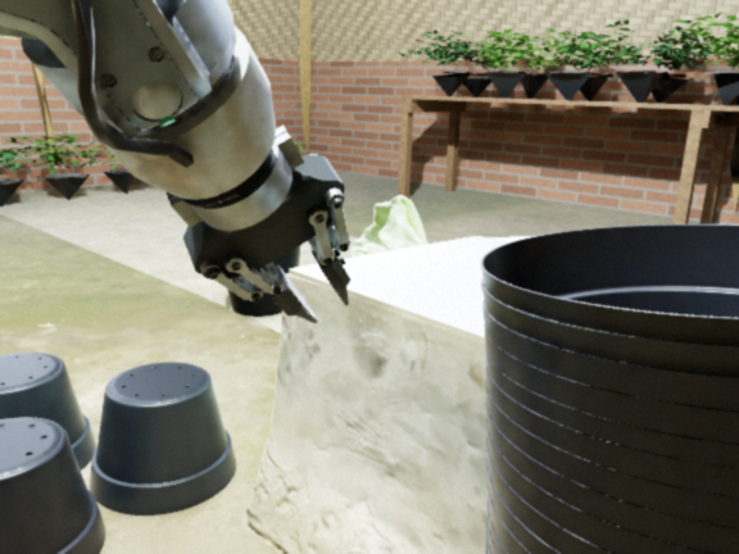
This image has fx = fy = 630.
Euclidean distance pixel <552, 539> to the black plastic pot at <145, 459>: 0.75 m
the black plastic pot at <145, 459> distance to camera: 0.90 m
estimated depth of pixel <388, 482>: 0.71 m
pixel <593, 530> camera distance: 0.26 m
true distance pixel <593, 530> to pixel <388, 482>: 0.47 m
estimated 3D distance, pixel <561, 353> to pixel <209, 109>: 0.17 m
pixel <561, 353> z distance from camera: 0.26 m
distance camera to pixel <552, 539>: 0.28 m
